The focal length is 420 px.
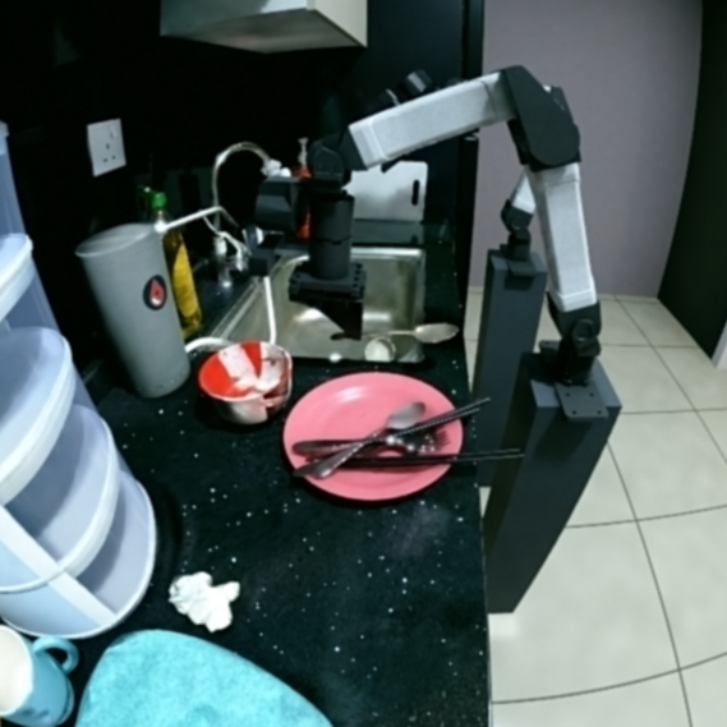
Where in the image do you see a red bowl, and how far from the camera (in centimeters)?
[235,374], 60.0 centimeters

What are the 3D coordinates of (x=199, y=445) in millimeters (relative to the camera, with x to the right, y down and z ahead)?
(-220, 112, 527)

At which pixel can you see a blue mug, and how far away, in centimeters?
(65, 645), 24.3 centimeters

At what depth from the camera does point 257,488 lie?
0.47 m

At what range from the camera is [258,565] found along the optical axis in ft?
1.27

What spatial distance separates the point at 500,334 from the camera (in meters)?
1.06

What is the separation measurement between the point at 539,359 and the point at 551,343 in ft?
0.17

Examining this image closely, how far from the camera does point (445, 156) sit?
1.21m

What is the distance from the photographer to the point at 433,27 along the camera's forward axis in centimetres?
96.1

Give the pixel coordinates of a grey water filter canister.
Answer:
(152,359)

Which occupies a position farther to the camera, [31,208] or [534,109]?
[31,208]

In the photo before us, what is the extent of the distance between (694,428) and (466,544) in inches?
72.57

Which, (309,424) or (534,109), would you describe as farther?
(309,424)

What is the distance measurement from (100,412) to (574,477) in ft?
2.61

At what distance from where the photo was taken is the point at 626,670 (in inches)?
31.82

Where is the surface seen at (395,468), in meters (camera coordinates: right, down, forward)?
(0.036, 0.124, 0.483)

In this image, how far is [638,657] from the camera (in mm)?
829

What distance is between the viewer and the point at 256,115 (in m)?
1.12

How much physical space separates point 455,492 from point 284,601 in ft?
0.73

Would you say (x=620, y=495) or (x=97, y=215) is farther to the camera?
(x=620, y=495)
